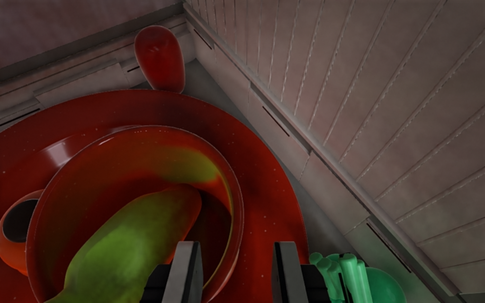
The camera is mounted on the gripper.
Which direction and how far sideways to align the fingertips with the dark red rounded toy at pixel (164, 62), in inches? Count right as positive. -2.3
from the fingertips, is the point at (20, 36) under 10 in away yep
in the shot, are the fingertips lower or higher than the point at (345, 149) lower
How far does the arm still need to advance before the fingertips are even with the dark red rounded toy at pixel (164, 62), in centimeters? 15.6
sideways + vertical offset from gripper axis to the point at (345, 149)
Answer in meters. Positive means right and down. [+0.056, -0.011]
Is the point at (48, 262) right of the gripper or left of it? left
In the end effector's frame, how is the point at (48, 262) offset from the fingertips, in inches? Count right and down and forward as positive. [-3.0, +0.5, +0.4]
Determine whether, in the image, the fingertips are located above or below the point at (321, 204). below
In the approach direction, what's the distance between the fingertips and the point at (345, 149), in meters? 0.061
